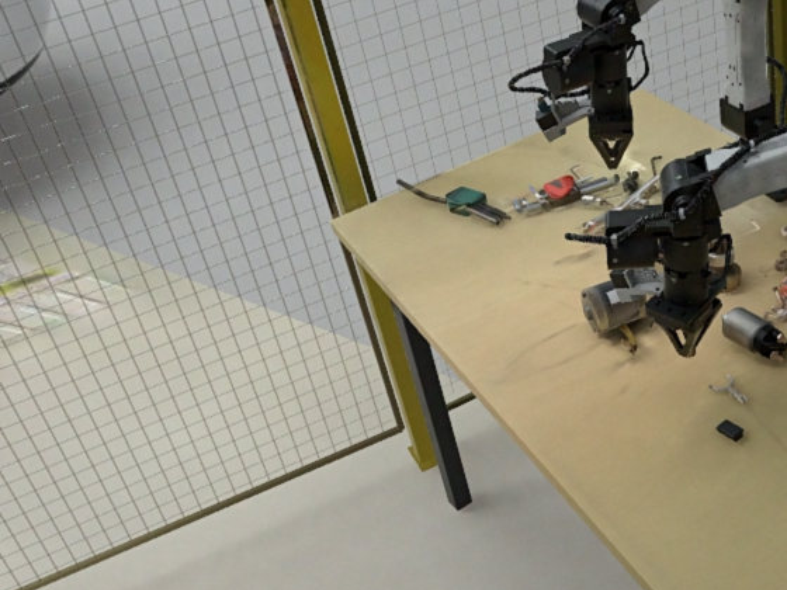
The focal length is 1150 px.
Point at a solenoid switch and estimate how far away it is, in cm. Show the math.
Pixel: (755, 333)
Edges: (721, 315), (785, 351)
Apparent span = sqrt((785 - 721)^2 + (351 - 315)^2) = 73 px
Actual span ≈ 10.9 cm
Distance = focal length * actual span / apparent span = 1150 * 10.9 / 73 = 171.7 cm
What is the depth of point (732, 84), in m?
1.87
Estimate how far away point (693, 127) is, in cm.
216.4
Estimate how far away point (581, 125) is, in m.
2.24
